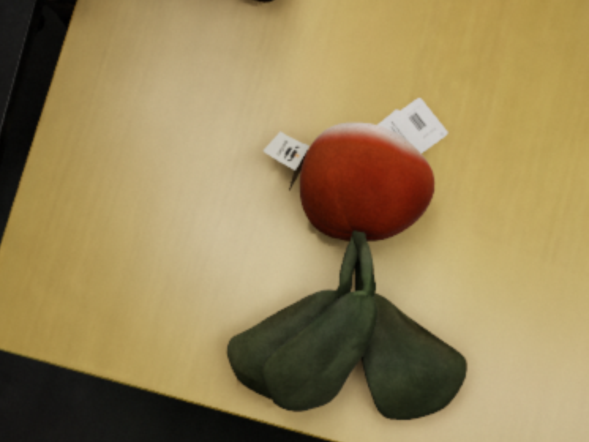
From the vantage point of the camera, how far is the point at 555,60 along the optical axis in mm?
640

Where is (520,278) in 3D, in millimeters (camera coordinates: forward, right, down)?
(618, 147, 37)

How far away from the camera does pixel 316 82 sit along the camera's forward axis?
2.097 feet

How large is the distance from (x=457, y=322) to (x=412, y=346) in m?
0.04

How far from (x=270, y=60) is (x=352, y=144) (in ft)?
0.37

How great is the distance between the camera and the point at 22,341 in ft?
2.02

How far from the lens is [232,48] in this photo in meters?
0.64

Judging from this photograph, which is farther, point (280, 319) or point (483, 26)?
point (483, 26)

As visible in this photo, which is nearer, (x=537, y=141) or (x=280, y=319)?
(x=280, y=319)

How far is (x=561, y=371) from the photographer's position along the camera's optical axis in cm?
60.9

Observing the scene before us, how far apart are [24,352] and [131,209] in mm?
119

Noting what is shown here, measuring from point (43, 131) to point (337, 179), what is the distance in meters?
0.21

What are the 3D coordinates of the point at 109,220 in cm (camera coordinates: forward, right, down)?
(62.6, -12.5, -0.1)

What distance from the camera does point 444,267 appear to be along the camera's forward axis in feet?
2.03

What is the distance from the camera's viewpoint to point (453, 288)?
61.7 centimetres

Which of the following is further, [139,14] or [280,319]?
[139,14]

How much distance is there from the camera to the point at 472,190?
2.057 feet

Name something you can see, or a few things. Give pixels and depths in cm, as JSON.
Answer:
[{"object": "red toy vegetable", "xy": [294, 355], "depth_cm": 55.4}]
